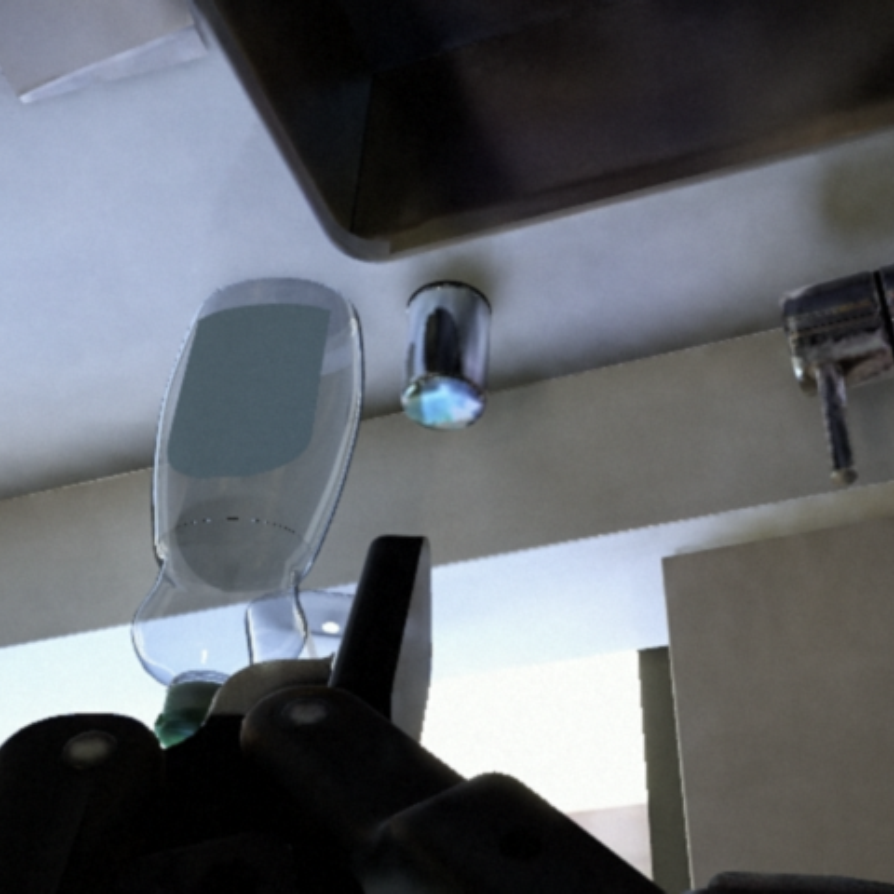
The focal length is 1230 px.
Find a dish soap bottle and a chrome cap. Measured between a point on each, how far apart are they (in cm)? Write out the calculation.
Dish soap bottle: at (256, 339), depth ~ 54.0 cm
Chrome cap: at (442, 336), depth ~ 54.6 cm
Gap across the image ~ 8.2 cm
Depth gap = 54.6 - 54.0 = 0.6 cm
Distance = sqrt(gap across the image**2 + depth gap**2) = sqrt(8.2**2 + 0.6**2) = 8.2 cm
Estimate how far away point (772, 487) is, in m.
0.533
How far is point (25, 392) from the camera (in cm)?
63.2
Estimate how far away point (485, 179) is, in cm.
57.7
